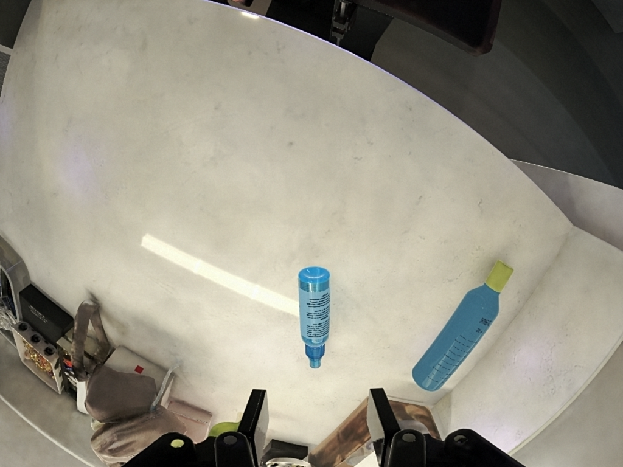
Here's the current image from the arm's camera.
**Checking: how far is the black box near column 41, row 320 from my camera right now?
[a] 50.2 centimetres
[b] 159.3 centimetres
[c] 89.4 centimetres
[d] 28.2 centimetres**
[d]

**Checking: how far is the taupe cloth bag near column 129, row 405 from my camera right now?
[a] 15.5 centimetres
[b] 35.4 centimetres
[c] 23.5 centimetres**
[c]

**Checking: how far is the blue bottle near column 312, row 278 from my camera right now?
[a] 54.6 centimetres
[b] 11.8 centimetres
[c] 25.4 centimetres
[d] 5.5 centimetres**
[c]

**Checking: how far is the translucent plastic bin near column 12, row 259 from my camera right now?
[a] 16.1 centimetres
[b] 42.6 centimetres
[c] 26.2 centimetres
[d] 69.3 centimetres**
[c]

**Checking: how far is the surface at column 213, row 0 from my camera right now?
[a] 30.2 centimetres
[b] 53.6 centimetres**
[a]

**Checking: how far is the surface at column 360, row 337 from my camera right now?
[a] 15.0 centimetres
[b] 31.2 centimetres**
[b]

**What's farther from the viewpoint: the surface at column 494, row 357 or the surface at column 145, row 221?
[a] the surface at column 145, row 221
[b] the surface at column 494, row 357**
[b]

